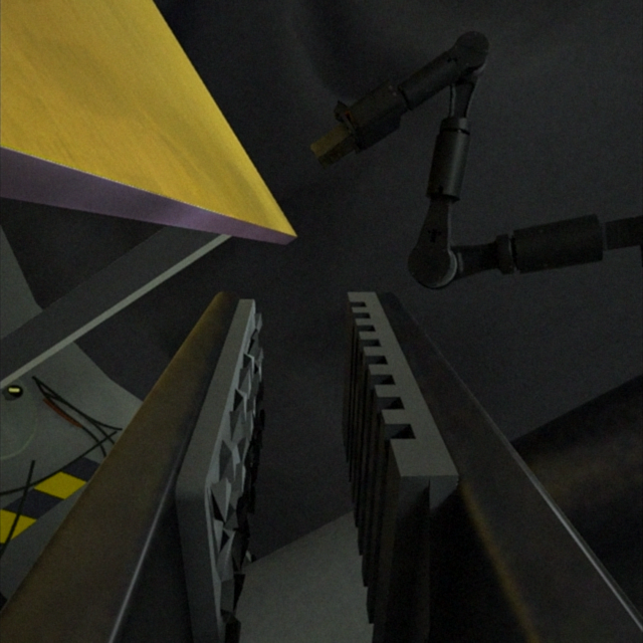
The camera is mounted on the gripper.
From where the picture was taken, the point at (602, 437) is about 13.6 in away.
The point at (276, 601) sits 14.9 in from the camera.
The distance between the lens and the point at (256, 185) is 25.8 in.
